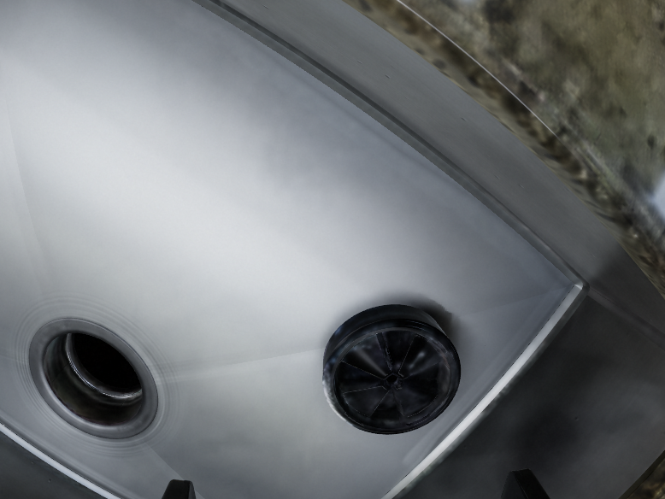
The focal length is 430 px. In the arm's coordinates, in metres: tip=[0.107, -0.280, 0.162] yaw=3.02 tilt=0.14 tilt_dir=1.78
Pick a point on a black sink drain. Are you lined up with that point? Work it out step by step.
Black sink drain: at (388, 344)
Spot straight below the gripper: (322, 286)
Offset right in the image ≈ 0.042 m
Offset up in the image ≈ -0.035 m
Image right, in the arm's axes = (cos(yaw), sin(yaw)) = (cos(3.02), sin(3.02)) = (-0.993, 0.121)
Image up, in the arm's axes = (-sin(yaw), cos(yaw)) = (-0.121, -0.993)
Move = offset right × image right + offset up × image up = 0.042 × (-0.993, 0.121) + (-0.035) × (-0.121, -0.993) = (-0.037, 0.040) m
Goal = tip + move = (0.107, -0.280) + (-0.037, 0.040) = (0.070, -0.240) m
Distance to move = √((-0.037)² + 0.040²) = 0.054 m
Lined up (within 0.02 m)? 0.054 ≥ 0.02, so no
